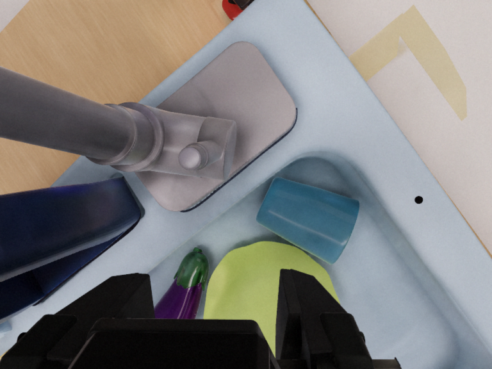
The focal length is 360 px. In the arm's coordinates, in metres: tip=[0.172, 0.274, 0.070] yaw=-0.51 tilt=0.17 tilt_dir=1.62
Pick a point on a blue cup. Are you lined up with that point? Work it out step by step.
Blue cup: at (318, 225)
Where the gripper would land: (243, 236)
Error right in the picture: about 0.042 m
Error up in the picture: about 0.015 m
Picture right, in the arm's axes = (cos(yaw), sin(yaw)) = (cos(-0.51), sin(-0.51)) = (0.873, -0.488)
Picture up, in the arm's axes = (-sin(yaw), cos(yaw)) = (0.488, 0.873)
Move = error right * picture right + error up * picture up = 0.042 * (0.873, -0.488) + 0.015 * (0.488, 0.873) = (0.044, -0.007) m
Goal = tip + move = (0.172, 0.274) + (0.044, -0.007) = (0.216, 0.267) m
Distance to move = sqrt(0.044^2 + (-0.007)^2) = 0.045 m
Lined up (within 0.02 m)? 0.045 >= 0.02, so no
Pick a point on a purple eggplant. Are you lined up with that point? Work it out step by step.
Purple eggplant: at (180, 302)
Where the gripper would land: (243, 236)
Error right in the picture: about -0.035 m
Error up in the picture: about -0.036 m
Picture right, in the arm's axes = (cos(yaw), sin(yaw)) = (cos(-0.51), sin(-0.51)) = (0.873, -0.488)
Picture up, in the arm's axes = (-sin(yaw), cos(yaw)) = (0.488, 0.873)
Move = error right * picture right + error up * picture up = -0.035 * (0.873, -0.488) + (-0.036) * (0.488, 0.873) = (-0.048, -0.014) m
Goal = tip + move = (0.172, 0.274) + (-0.048, -0.014) = (0.124, 0.260) m
Distance to move = sqrt((-0.048)^2 + (-0.014)^2) = 0.050 m
Lined up (within 0.02 m)? 0.050 >= 0.02, so no
